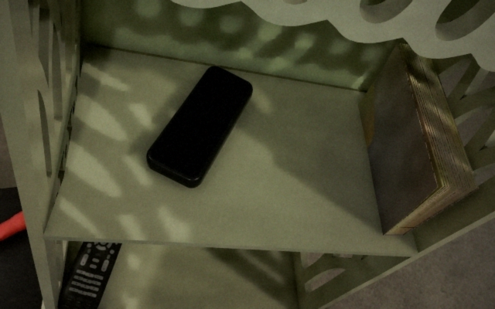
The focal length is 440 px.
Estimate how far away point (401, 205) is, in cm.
44.0
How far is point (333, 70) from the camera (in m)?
0.549
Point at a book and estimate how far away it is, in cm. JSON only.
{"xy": [418, 183], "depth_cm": 41.4}
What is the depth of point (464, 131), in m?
1.851
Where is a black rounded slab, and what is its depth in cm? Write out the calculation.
Location: (181, 137)
Opposite edges: (176, 111), (225, 140)
Span in pixels = sqrt((225 - 176)**2 + (140 - 111)**2) = 57 px
Physical span ~ 5.8 cm
Depth = focal length * physical span / span in pixels = 440 * 5.8 / 57 = 44.8 cm
